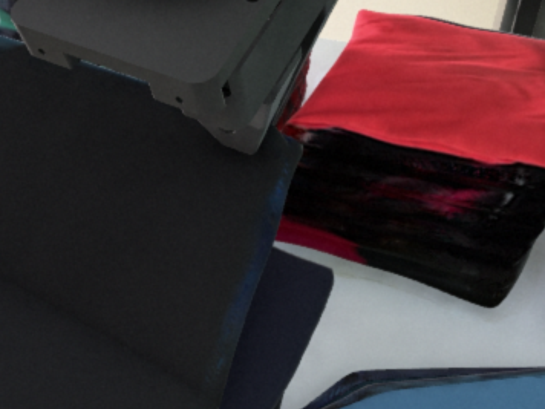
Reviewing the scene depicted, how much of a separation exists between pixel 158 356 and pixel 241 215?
6.0 cm

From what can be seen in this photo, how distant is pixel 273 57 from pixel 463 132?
194 mm

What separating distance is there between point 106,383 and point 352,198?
6.89 inches

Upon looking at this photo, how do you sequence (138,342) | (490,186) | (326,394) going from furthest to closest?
(490,186) → (326,394) → (138,342)

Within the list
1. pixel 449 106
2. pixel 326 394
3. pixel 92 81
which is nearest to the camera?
pixel 92 81

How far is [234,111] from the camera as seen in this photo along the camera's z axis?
0.205 m

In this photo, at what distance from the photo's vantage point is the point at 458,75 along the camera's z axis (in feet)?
1.424

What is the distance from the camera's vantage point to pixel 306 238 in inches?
16.57

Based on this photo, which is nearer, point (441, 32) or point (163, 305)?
point (163, 305)

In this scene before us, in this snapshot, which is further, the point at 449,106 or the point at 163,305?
the point at 449,106

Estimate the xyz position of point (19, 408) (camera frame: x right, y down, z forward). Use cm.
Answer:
(-8.2, 6.6, 25.1)

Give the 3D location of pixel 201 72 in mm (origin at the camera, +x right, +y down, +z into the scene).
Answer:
(-17, -32, 188)

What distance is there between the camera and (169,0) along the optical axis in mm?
202

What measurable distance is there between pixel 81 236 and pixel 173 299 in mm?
45

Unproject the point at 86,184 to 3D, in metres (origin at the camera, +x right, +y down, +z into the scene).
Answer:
(-0.073, -0.008, 0.305)

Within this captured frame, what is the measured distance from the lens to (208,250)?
11.45 inches

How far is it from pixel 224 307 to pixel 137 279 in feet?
0.114

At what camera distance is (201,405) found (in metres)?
0.272

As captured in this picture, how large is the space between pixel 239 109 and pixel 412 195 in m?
0.198

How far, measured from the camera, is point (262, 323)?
31.0 cm

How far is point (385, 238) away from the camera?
1.328 ft

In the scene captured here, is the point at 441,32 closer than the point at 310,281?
No

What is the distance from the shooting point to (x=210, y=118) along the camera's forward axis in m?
0.211
